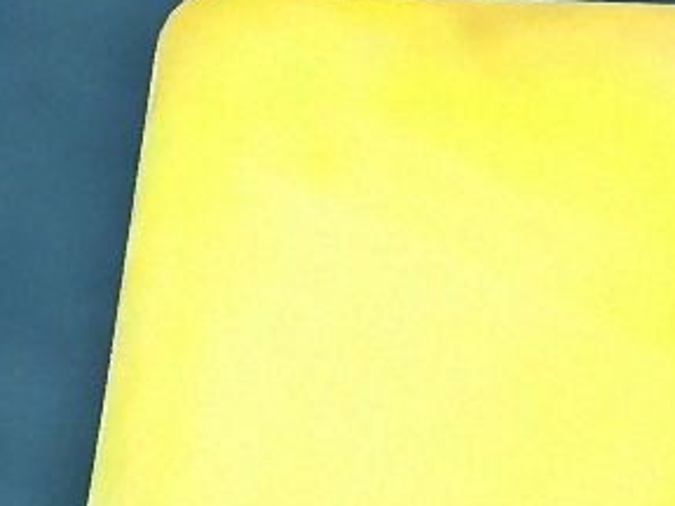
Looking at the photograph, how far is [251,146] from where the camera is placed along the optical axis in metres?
0.557

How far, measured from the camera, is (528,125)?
1.816ft

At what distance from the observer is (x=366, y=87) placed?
0.558 meters

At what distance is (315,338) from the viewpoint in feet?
1.794

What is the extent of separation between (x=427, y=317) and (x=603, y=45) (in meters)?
0.035

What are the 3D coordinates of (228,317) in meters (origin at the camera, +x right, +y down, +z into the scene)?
(-0.011, 0.006, 0.550)

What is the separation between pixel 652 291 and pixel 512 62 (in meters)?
0.030

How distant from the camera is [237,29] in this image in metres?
0.564

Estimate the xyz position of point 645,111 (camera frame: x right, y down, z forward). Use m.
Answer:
(0.031, -0.014, 0.552)

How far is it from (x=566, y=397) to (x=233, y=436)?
3.4 cm

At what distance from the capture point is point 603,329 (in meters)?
0.542

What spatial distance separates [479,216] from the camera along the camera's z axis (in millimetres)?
550

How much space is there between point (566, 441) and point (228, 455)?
34 mm

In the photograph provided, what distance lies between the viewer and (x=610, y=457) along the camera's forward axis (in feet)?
1.760

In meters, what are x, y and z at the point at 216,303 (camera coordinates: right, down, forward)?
(-0.012, 0.005, 0.551)

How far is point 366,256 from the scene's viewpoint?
1.804 feet

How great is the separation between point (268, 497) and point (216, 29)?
5.3cm
